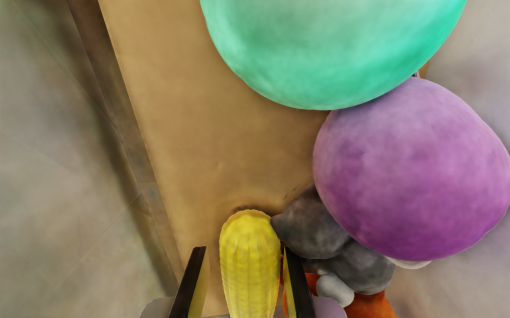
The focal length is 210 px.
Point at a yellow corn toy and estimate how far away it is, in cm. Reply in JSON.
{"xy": [242, 257], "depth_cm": 9.4}
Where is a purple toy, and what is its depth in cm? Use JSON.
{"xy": [381, 189], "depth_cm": 6.0}
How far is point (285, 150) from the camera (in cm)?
11.0
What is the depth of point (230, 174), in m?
0.112
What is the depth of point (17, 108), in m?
0.067
